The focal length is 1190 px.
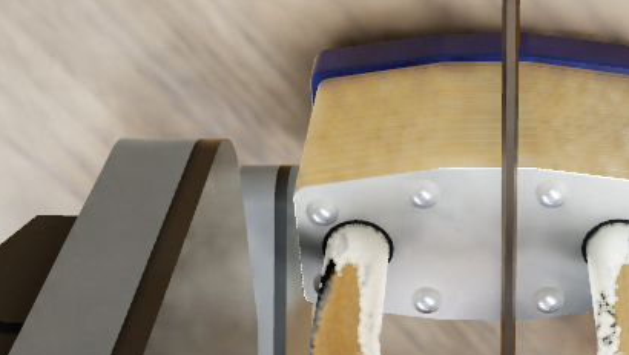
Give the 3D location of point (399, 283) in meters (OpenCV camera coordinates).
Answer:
(0.011, 0.014, 0.158)

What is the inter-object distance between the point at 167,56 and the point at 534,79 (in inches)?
2.27

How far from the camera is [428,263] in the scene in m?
0.156

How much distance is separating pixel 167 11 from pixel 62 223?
4.30 inches

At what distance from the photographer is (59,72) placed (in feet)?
0.626

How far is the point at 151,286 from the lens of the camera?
0.064 m

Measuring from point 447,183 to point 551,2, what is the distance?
41mm

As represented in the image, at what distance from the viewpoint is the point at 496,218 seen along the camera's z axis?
0.494ft

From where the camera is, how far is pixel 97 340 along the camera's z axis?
6.1cm

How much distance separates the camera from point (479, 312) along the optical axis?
0.523 ft

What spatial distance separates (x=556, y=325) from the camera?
0.207 m

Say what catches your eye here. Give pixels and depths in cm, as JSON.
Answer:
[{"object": "metal padlock", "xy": [436, 112], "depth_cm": 15.9}]

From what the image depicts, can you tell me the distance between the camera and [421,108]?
161 millimetres

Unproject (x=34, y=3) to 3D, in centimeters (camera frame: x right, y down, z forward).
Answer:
(-4.1, -2.6, 18.5)

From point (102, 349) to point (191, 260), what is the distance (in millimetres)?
10
